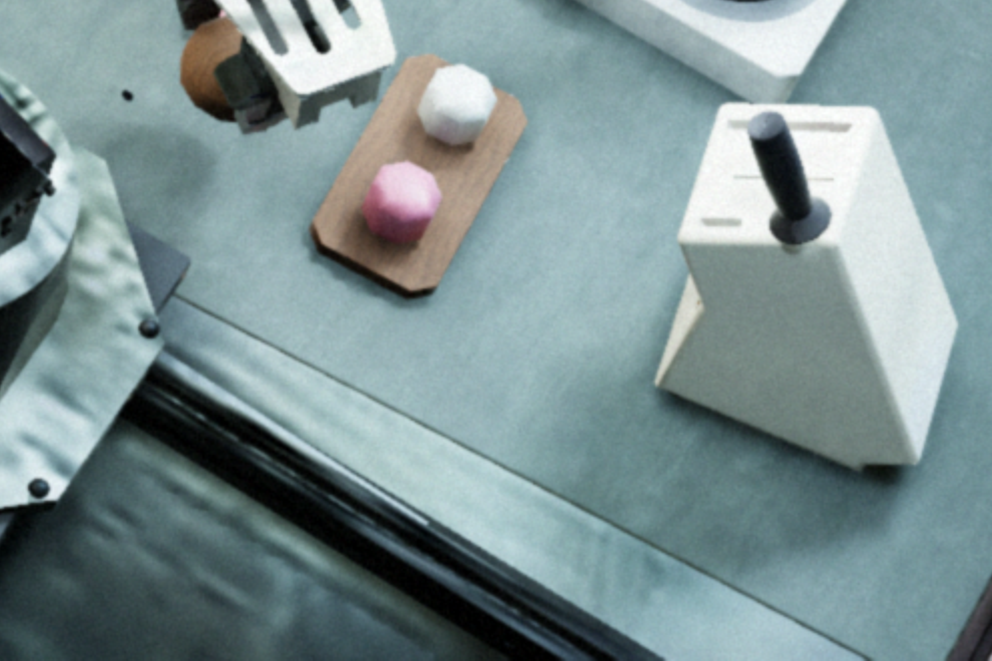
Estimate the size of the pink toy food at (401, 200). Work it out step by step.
True size: about 3.1 cm
Endpoints: (383, 238), (418, 168)
Size in pixels = sqrt((418 - 383)^2 + (238 - 168)^2) = 78 px
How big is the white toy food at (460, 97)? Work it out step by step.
True size: about 3.1 cm
Endpoints: (439, 140), (474, 70)
Size in pixels = sqrt((474 - 439)^2 + (140 - 70)^2) = 78 px
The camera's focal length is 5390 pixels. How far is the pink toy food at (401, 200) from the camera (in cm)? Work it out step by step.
Distance = focal length * true size / size in pixels = 5390 * 3.1 / 78 = 214.2 cm
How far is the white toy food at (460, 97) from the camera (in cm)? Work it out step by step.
Distance = focal length * true size / size in pixels = 5390 * 3.1 / 78 = 214.2 cm
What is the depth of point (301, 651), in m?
2.04
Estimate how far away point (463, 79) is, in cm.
216.5
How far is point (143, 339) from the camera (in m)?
2.06
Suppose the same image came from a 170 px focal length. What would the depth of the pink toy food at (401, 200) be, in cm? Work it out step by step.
Distance = focal length * true size / size in pixels = 170 * 3.1 / 78 = 6.8 cm
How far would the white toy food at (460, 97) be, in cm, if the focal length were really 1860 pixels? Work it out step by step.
Distance = focal length * true size / size in pixels = 1860 * 3.1 / 78 = 73.9 cm
